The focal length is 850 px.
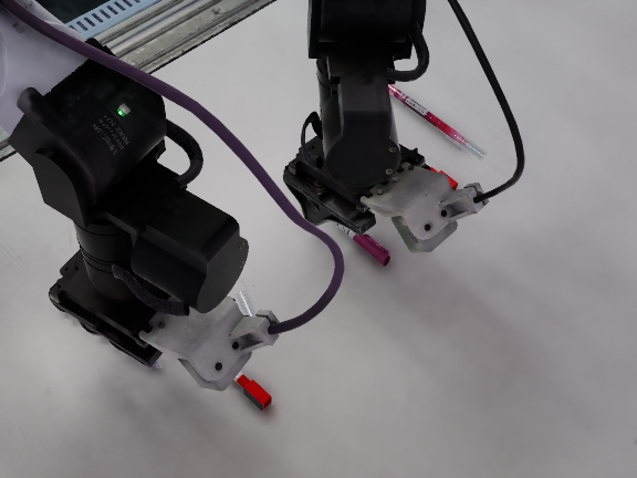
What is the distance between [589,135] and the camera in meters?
0.959

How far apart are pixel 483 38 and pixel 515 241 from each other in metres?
0.304

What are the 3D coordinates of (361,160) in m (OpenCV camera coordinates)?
(0.032, -0.058, 0.636)

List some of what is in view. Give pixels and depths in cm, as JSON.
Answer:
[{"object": "purple pen cap", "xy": [366, 246], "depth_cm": 83.8}, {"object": "red pen cap", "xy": [254, 390], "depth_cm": 73.8}]

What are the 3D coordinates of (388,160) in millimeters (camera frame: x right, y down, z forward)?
(53, -58, 638)

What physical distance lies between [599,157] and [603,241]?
0.115 m

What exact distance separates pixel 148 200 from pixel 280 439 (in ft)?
0.938

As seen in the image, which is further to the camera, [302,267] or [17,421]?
[302,267]

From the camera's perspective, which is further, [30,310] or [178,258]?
[30,310]

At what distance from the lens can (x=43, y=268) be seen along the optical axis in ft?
2.661

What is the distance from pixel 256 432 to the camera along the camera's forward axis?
0.730 m

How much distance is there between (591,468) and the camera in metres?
0.732

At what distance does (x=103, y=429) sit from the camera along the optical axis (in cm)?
72.1

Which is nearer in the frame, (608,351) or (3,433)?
(3,433)

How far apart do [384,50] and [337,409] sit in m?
0.311

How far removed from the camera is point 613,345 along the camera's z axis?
80.3cm

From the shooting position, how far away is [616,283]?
2.770 ft

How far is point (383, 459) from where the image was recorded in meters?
0.723
